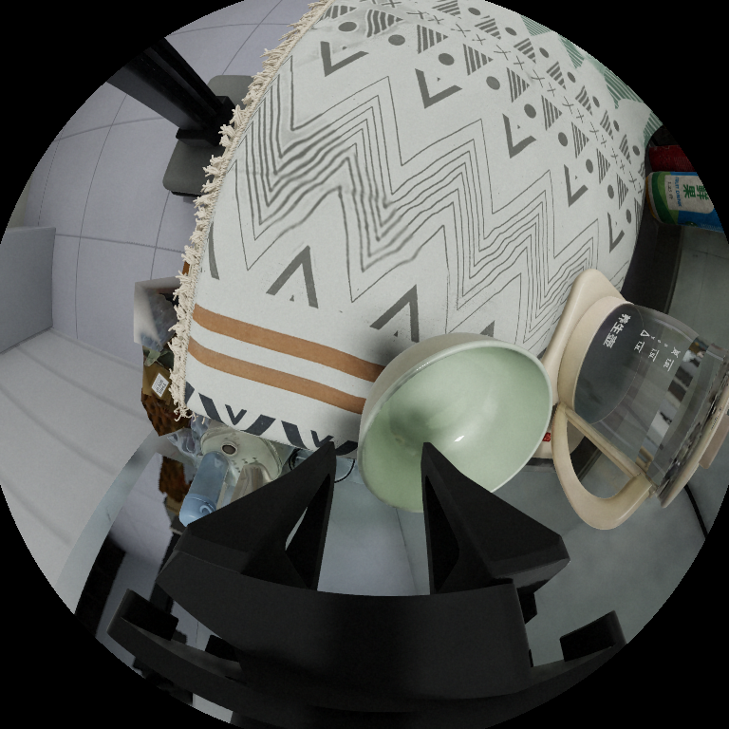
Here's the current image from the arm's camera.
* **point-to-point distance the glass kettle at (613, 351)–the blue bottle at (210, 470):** 67.8 cm
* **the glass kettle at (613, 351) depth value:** 14.6 cm
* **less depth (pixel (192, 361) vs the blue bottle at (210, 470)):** pixel (192, 361)
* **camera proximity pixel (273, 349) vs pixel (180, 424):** pixel (273, 349)
